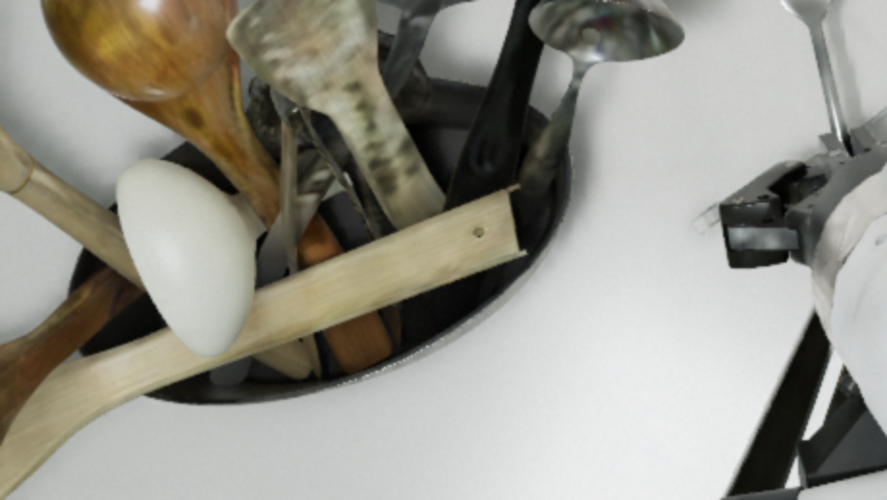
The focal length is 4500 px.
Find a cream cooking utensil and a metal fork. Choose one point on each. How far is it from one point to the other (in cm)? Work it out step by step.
Cream cooking utensil: at (203, 251), depth ≈ 176.7 cm
Metal fork: at (810, 0), depth ≈ 187.6 cm
Difference in the image plane ≈ 26.3 cm
Depth difference = 187.6 − 176.7 = 10.9 cm
Total distance = √(difference in the image plane² + depth difference²) = √(26.3² + 10.9²) = 28.5 cm
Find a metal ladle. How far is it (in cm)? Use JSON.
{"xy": [627, 18], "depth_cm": 175.7}
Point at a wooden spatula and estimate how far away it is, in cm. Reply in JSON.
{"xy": [313, 24], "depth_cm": 167.2}
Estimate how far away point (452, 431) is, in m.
1.94
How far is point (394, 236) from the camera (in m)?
1.82
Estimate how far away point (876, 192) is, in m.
1.66
